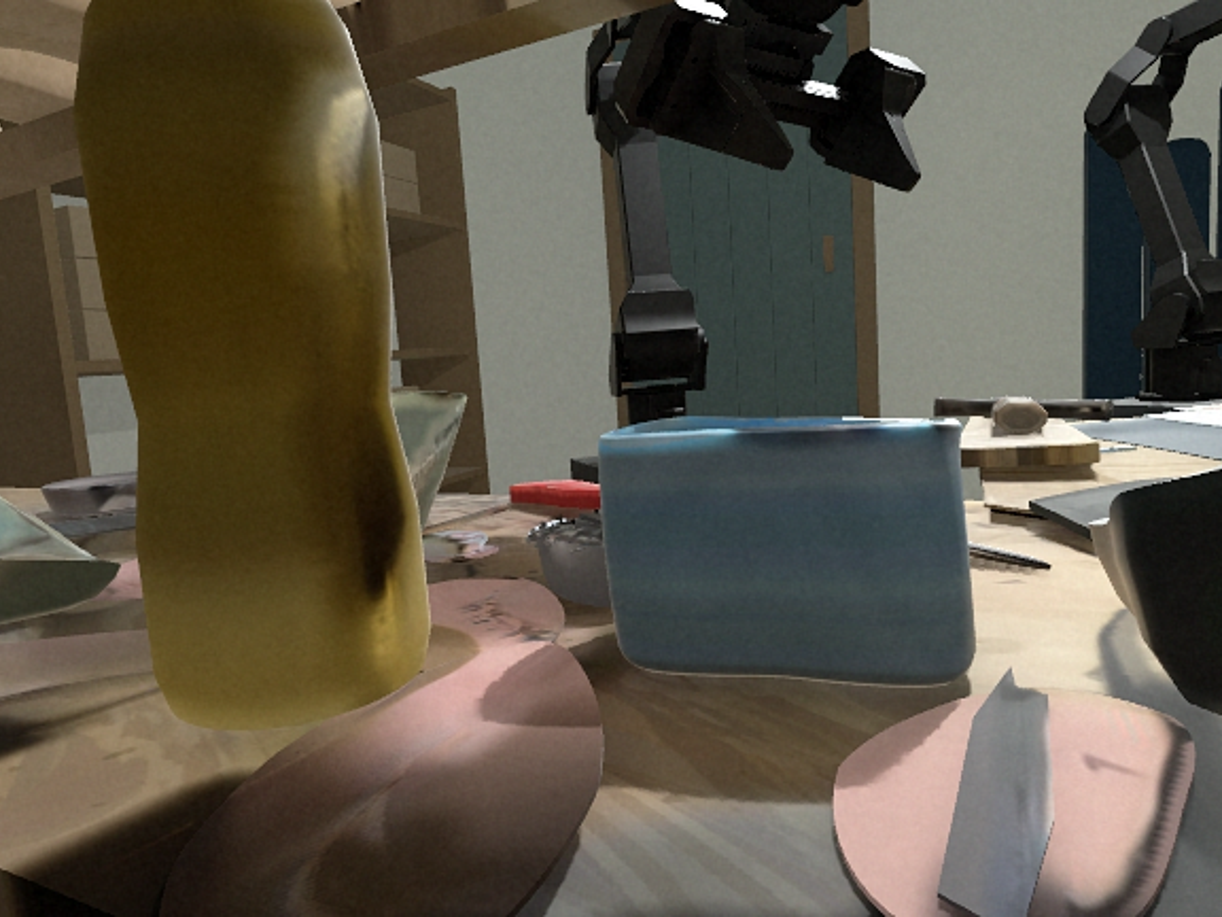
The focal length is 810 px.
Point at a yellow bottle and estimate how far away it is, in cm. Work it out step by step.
Location: (255, 132)
Edges: (123, 373), (390, 334)
Apparent size = √((390 - 123)² + (373 - 334)²) = 270 px
True size ≈ 7.4 cm
Distance from the camera = focal length · true size / apparent size = 810 · 7.4 / 270 = 22.2 cm
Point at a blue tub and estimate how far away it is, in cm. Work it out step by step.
Location: (813, 574)
Edges: (604, 549), (969, 553)
Apparent size = √((969 - 604)² + (553 - 549)²) = 365 px
True size ≈ 10.0 cm
Distance from the camera = focal length · true size / apparent size = 810 · 10.0 / 365 = 22.2 cm
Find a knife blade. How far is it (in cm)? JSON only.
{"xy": [1006, 854], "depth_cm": 14.7}
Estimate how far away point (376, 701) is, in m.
0.240
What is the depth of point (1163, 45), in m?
0.911
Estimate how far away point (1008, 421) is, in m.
0.544
